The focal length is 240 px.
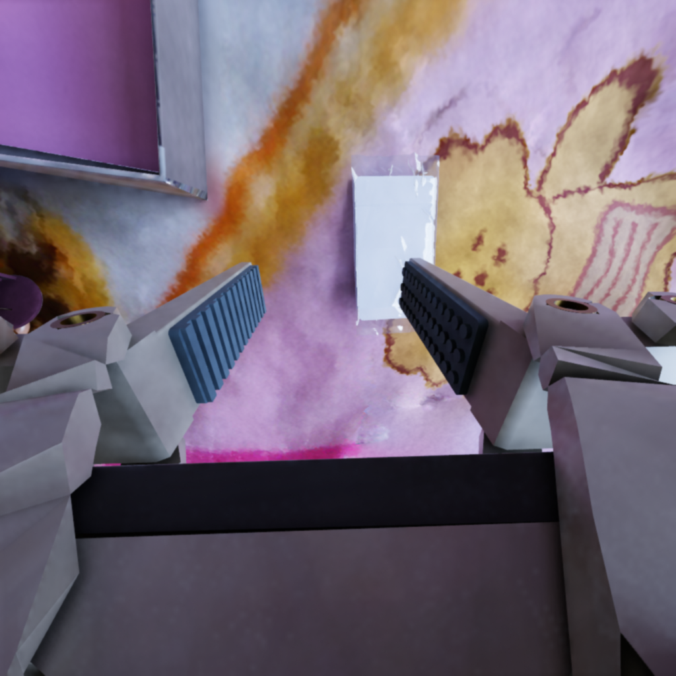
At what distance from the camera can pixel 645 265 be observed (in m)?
0.16

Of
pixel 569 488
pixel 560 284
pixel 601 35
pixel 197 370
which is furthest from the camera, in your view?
pixel 560 284

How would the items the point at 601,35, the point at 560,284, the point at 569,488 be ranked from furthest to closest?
the point at 560,284 → the point at 601,35 → the point at 569,488

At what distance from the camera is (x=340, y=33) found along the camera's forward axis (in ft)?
0.33

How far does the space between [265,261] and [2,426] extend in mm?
126

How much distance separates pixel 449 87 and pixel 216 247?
0.437ft

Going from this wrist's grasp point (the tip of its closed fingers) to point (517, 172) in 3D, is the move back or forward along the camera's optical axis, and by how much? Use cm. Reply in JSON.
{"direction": "forward", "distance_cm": 2.8}

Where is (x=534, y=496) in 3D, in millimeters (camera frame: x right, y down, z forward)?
(14, 12, 18)

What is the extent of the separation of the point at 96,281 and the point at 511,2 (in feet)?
0.76

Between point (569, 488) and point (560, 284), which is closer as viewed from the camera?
point (569, 488)

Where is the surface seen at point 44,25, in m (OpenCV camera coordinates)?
(-0.104, -0.111, 0.086)

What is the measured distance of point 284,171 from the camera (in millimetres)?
118

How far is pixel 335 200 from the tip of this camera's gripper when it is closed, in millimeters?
54

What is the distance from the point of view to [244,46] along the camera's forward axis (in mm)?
100

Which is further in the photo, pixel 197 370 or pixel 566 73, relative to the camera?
pixel 566 73

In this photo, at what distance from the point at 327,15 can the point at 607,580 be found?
166mm

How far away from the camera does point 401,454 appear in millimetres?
213

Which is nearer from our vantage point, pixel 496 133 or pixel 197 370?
pixel 197 370

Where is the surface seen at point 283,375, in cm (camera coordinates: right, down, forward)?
(-3.7, 2.5, 16.6)

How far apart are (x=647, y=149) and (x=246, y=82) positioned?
0.690 ft

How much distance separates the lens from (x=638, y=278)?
16.4 cm

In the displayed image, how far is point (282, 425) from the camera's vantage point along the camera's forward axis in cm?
18.5

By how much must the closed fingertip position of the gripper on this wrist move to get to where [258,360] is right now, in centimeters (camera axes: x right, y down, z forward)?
(-4.9, 3.7, 5.8)

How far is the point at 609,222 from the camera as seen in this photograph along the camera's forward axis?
5.73 inches

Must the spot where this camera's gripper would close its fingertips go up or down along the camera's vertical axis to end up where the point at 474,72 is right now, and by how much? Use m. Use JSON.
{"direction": "up", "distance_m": 0.097}

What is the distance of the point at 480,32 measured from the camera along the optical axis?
105 mm
